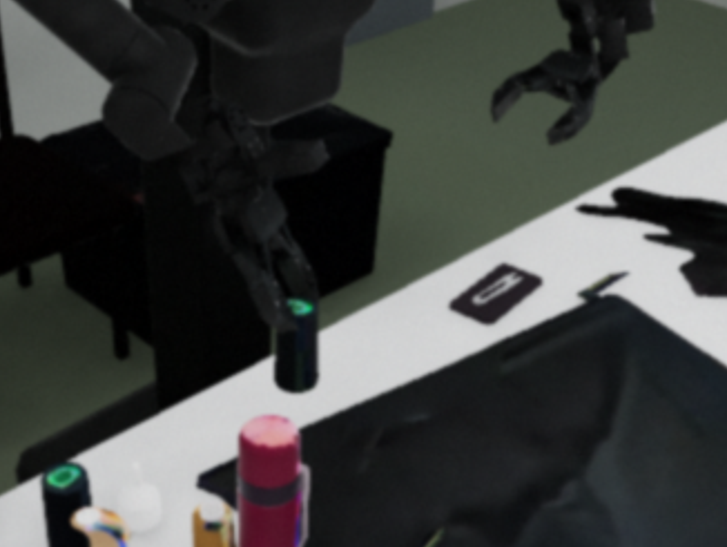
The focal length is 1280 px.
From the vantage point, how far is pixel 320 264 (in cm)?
325.0

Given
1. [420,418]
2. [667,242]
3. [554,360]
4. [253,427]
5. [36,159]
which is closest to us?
[253,427]

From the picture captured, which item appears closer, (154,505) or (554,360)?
(154,505)

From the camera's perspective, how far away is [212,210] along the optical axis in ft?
6.57

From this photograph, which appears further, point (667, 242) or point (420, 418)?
point (667, 242)

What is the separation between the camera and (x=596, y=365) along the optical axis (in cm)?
182.6

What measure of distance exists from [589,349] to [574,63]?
42.8 cm

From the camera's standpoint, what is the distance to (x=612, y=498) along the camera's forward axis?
1.58 meters

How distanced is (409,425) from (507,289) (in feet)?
1.22

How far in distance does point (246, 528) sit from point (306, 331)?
26.9 cm

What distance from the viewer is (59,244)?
2677 millimetres

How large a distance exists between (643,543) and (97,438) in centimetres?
120.7

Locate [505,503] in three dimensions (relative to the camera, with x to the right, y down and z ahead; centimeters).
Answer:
(17.3, 28.2, 157.1)

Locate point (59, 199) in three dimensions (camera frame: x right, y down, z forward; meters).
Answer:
(-0.669, -0.162, 2.803)

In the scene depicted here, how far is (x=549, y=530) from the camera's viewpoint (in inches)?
60.20

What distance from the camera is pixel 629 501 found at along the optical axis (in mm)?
1576

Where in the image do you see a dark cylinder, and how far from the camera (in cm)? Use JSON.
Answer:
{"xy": [295, 369], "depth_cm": 154.6}

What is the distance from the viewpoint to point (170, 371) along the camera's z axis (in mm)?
2245
